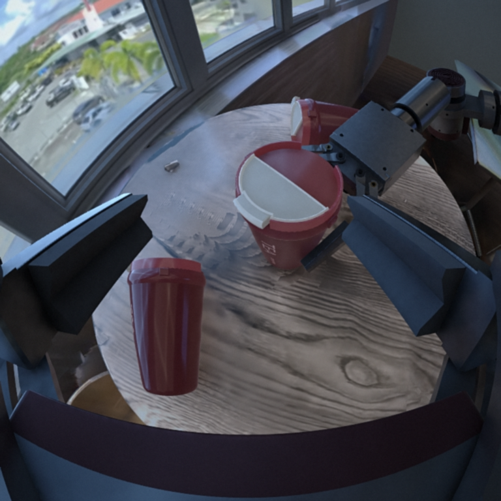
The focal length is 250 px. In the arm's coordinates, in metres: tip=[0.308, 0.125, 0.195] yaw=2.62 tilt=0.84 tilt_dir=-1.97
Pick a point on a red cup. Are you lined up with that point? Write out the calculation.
Red cup: at (158, 355)
Where the gripper would land if lowered straight down: (267, 291)
Gap right in the image ≈ -0.099 m
Gap up in the image ≈ -0.078 m
Image right, in the arm's axes = (cos(yaw), sin(yaw)) = (cos(2.62), sin(2.62)) = (-0.867, 0.498)
Image up, in the arm's axes = (-sin(yaw), cos(yaw)) = (-0.498, -0.867)
Move = gap right · image right + gap up · image up = -0.099 · (-0.867, 0.498) + (-0.078) · (-0.498, -0.867) = (0.125, 0.018) m
Goal = tip + move = (0.308, 0.125) + (0.125, 0.018) = (0.433, 0.143) m
Distance to move = √(0.125² + 0.018²) = 0.126 m
Lined up (within 0.02 m)? 0.126 ≥ 0.02, so no
